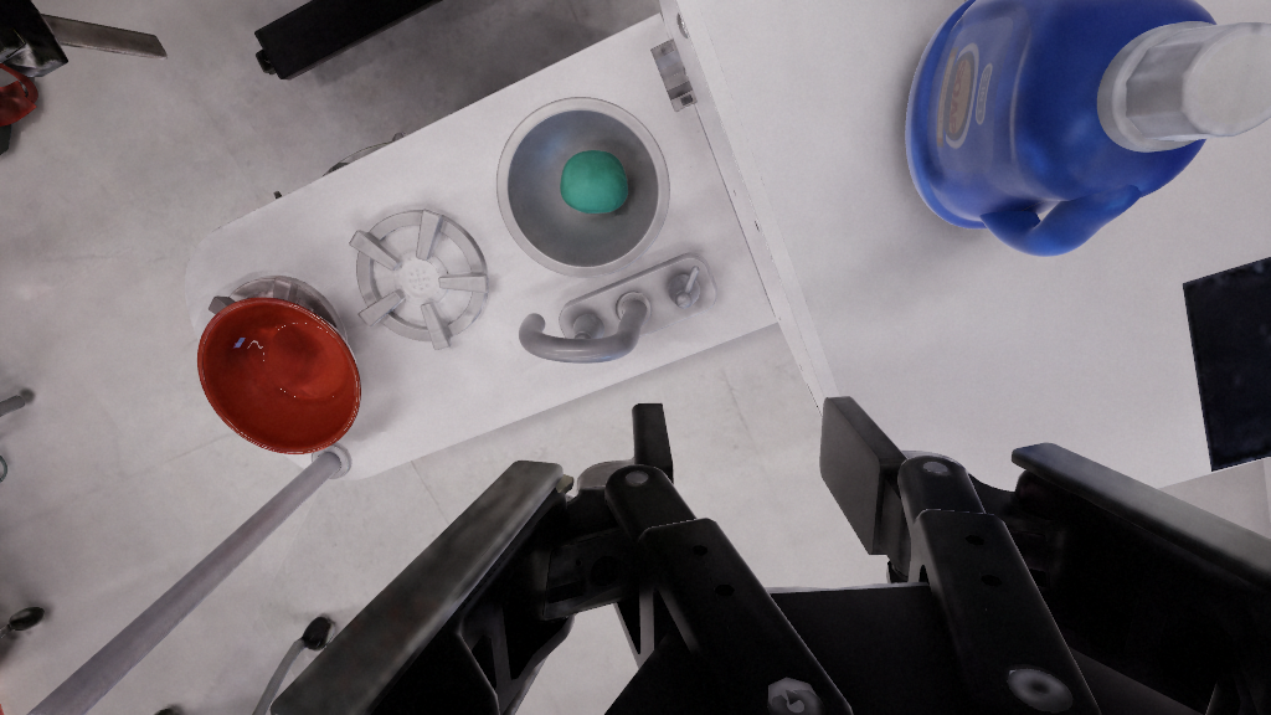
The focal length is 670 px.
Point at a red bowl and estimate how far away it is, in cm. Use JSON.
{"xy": [258, 379], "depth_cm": 68.8}
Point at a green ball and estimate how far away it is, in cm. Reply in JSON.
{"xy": [602, 191], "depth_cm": 64.2}
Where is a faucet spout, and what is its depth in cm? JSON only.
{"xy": [529, 332], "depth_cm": 53.7}
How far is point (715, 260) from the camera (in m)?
0.65
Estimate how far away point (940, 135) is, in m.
0.21
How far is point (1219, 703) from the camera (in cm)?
8.6
